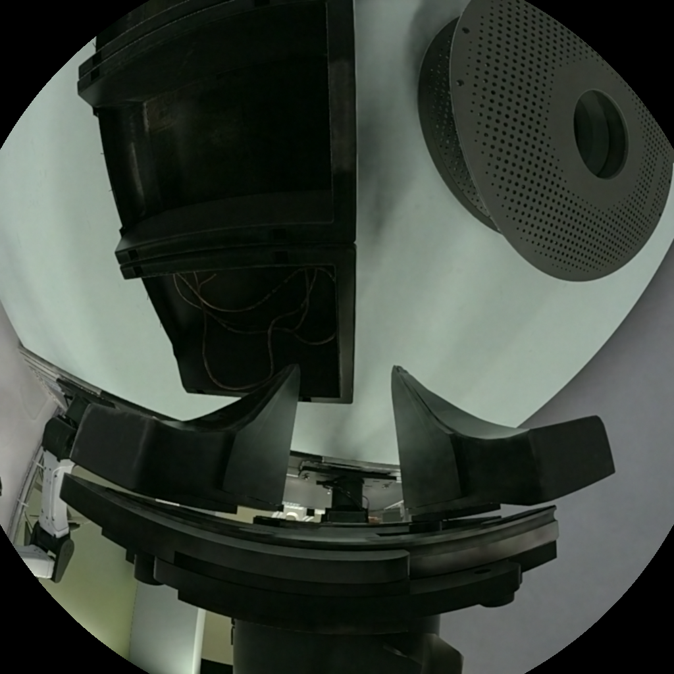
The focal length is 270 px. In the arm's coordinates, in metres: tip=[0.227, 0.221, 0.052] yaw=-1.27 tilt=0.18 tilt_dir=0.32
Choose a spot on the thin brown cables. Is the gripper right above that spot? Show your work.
Thin brown cables: pixel (329, 272)
Going straight down, the gripper lands at: (346, 343)
Error right in the picture: about -0.013 m
Error up in the picture: about 0.011 m
Picture right, in the arm's axes = (cos(yaw), sin(yaw)) = (cos(-1.27), sin(-1.27)) = (0.296, -0.955)
Picture up, in the arm's axes = (-sin(yaw), cos(yaw)) = (0.955, 0.296)
Move = error right * picture right + error up * picture up = -0.013 * (0.296, -0.955) + 0.011 * (0.955, 0.296) = (0.007, 0.016) m
Target = tip + move = (0.227, 0.221) + (0.007, 0.016) = (0.234, 0.237) m
Distance to move = sqrt(0.007^2 + 0.016^2) = 0.017 m
Lined up (within 0.02 m)? 0.017 < 0.02, so yes
